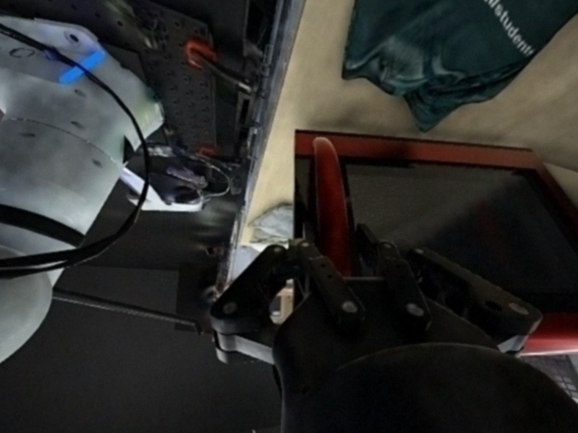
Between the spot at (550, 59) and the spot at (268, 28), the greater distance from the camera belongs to the spot at (268, 28).
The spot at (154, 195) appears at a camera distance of 0.470 meters.
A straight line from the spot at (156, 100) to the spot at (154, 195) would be 0.214 meters long.
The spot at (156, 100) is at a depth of 0.342 meters.
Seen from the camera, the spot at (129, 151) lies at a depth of 0.307 meters.
